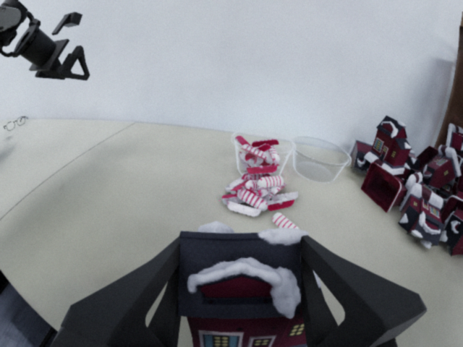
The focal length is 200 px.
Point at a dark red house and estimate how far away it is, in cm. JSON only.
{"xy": [427, 215], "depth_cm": 23.5}
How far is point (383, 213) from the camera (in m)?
0.32
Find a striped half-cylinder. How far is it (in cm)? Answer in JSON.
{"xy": [255, 199], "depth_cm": 30.8}
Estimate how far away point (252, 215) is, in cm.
29.9
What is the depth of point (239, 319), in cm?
8.5
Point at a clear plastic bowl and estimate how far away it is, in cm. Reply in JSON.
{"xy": [310, 152], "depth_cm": 48.2}
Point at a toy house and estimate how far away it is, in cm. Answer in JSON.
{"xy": [437, 177], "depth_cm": 30.2}
